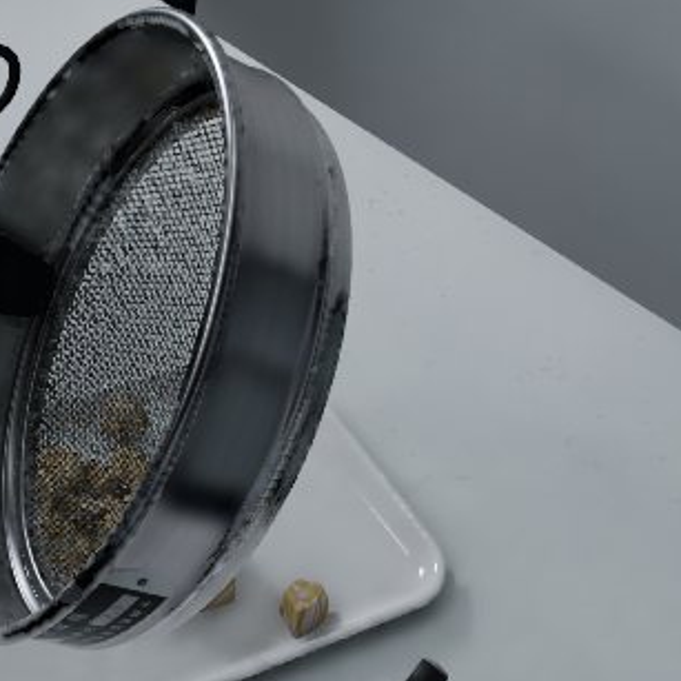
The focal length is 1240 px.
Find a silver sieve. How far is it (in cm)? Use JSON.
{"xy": [107, 85], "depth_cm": 43.8}
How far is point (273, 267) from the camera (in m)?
0.33
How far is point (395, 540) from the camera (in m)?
0.65
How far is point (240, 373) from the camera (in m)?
0.32
